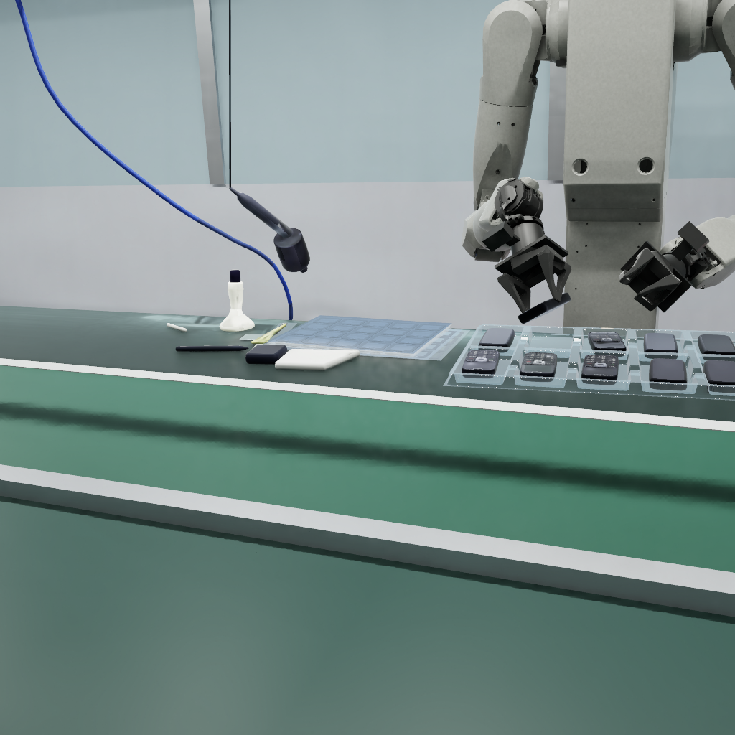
camera proximity the spot at pixel <115, 588> vs the blue hose near <37, 59> = The spot at pixel <115, 588>.
depth of the large translucent sheet near <354, 339> = 150.6 centimetres.
the black keypad phone near <528, 360> range from camera = 132.3 centimetres.
the spot at pixel <421, 420> camera distance = 113.5 centimetres.
more remote of the spot at pixel <654, 690> and the spot at pixel <710, 156> = The spot at pixel <710, 156>.
less depth (the spot at pixel <87, 541> vs the spot at pixel <619, 604>) = The spot at pixel <619, 604>.
d(the black keypad phone near <528, 360>, the blue hose near <37, 59>) = 93.0 centimetres.
Euclidean distance the spot at pixel <413, 656> to the large translucent sheet near <354, 339> = 91.6 centimetres.
